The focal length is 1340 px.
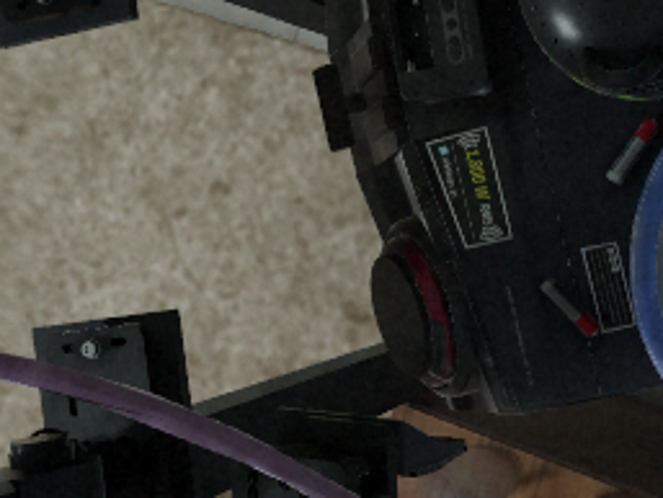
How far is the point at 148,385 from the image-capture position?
2.713 ft

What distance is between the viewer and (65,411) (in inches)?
33.36

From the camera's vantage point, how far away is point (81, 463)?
0.717 metres

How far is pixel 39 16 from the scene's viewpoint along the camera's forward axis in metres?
0.845

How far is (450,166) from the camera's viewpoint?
85.7cm

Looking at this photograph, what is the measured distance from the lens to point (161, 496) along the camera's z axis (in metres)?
0.825

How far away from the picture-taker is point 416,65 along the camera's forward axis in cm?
84.8

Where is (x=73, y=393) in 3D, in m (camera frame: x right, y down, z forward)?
(-0.059, 0.033, 0.311)

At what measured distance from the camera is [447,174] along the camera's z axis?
0.858m

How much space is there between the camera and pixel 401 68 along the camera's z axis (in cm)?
84.3
